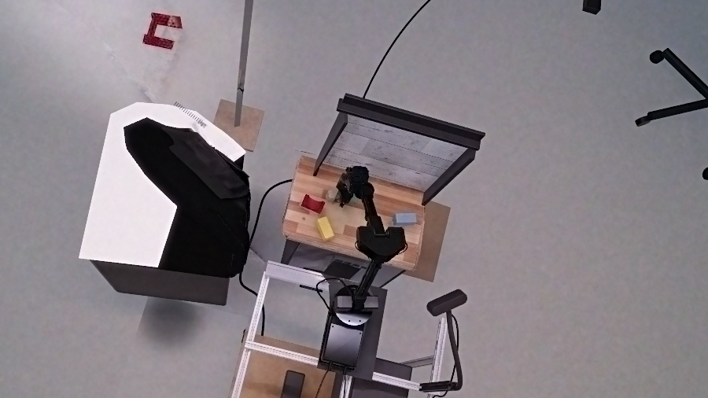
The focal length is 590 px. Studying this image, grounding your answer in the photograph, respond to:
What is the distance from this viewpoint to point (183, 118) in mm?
1738

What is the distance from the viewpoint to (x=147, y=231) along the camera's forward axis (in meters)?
1.601

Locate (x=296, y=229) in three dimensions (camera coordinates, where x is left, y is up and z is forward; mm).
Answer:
(163, -86, 1654)

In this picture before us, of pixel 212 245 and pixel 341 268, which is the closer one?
pixel 212 245

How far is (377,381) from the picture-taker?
156.6 cm

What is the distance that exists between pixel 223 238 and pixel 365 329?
0.469 metres

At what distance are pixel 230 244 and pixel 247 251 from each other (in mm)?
64

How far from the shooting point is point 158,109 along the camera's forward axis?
1.728 m

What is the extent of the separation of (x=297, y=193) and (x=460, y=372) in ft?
2.217

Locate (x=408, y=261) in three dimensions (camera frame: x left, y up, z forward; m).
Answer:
(-0.155, -0.180, 1.699)

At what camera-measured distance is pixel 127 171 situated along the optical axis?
164.4cm

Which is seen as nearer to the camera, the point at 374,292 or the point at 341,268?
the point at 374,292

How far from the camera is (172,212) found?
163.5 cm

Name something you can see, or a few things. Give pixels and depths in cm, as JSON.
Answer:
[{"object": "large box", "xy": [162, 248], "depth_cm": 159.4}, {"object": "black jacket", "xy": [155, 151], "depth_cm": 165.6}]

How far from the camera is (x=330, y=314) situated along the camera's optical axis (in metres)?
1.555

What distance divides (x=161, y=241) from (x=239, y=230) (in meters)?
0.219

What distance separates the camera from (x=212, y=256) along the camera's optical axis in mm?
1625

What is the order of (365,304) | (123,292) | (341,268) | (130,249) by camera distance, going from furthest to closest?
1. (123,292)
2. (341,268)
3. (130,249)
4. (365,304)
